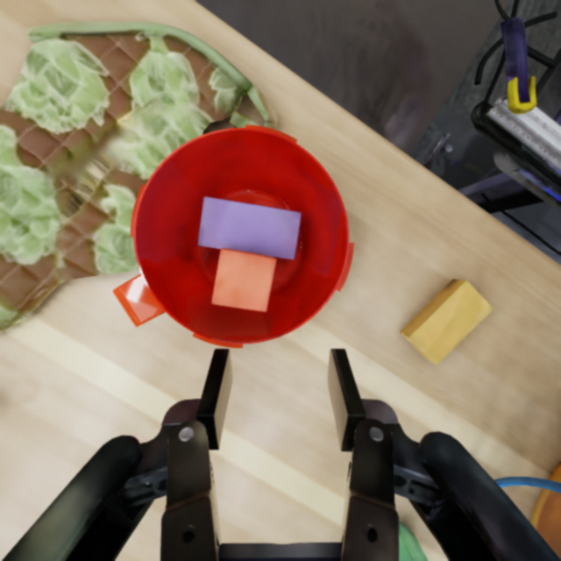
**Question:** Before grasping the purple block at [239, 219], what lateral and vertical alignment move is needed?
**Answer:** Left: 0.031 m; up: 0.038 m

**Question:** Before grasping the red block at [236, 287], what lateral and vertical alignment move is needed?
**Answer:** Left: 0.028 m; up: 0.009 m

**Question:** Before grasping pixel [190, 220], what lateral and vertical alignment move is needed?
**Answer:** Left: 0.077 m; up: 0.030 m

**Question:** For alignment with the yellow block at [424, 333], is a rightward move of the end effector required? (Y/N)
**Answer:** Y

**Question:** Would moving the gripper 0.025 m in its pointing direction leave it still before the red block at [236, 287]? (Y/N)
**Answer:** Y

**Question:** How far to go forward till I'm level with the yellow block at [424, 333]?
**Answer:** ~0.101 m

**Question:** Estimate the distance from the fingertips to pixel [10, 263].
**Answer:** ~0.252 m

**Question:** Please say whether pixel [455, 280] lies to the right of the robot's hand. (Y/N)
**Answer:** Y

